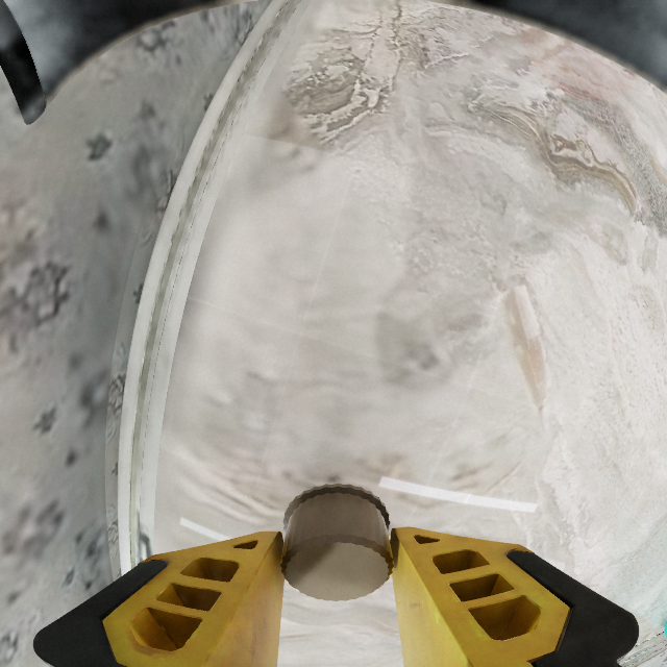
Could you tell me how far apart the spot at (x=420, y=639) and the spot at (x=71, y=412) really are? 16.3 cm.
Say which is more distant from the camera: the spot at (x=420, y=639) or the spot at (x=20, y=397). The spot at (x=20, y=397).
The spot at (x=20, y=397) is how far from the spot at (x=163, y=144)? 13.1 cm.
